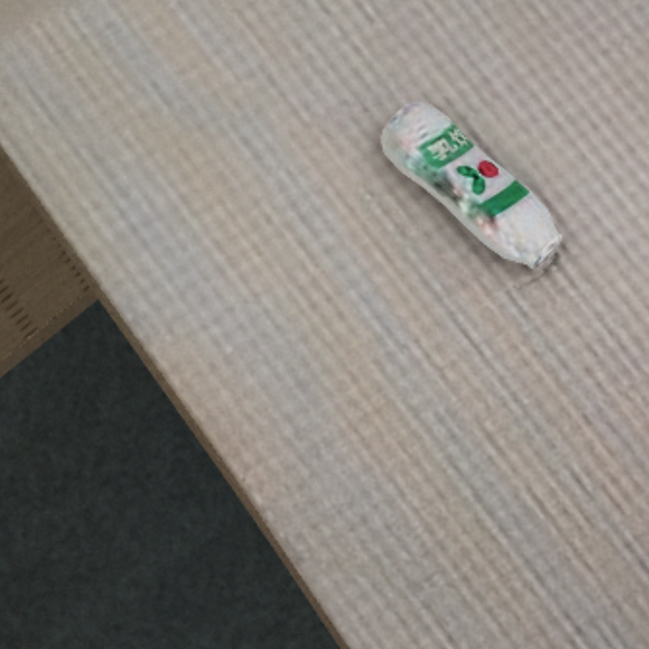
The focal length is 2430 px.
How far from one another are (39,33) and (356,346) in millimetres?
269

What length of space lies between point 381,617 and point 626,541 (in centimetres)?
14.0

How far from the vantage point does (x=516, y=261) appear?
1.363 m

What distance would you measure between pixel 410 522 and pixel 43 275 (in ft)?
2.412

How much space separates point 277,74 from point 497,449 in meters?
0.258

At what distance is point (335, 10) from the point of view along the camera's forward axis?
56.24 inches

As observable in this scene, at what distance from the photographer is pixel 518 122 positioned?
4.597 ft

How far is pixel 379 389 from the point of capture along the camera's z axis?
1364 mm

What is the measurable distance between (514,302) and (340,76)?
17.0 centimetres

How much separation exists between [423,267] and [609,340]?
0.113 metres

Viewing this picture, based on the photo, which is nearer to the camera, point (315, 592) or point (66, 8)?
point (315, 592)

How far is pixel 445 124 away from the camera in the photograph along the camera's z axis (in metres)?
1.367

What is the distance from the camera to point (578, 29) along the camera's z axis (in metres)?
1.414

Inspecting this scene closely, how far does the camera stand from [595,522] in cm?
133.4

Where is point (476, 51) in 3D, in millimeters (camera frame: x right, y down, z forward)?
(88, -159, 1415)

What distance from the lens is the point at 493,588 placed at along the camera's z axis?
1.328 m

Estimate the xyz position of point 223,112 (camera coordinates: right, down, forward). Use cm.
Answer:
(-5.9, -12.3, 141.6)

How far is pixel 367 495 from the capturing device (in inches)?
53.05

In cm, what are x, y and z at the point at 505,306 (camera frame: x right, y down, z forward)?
(10.2, -1.0, 137.2)
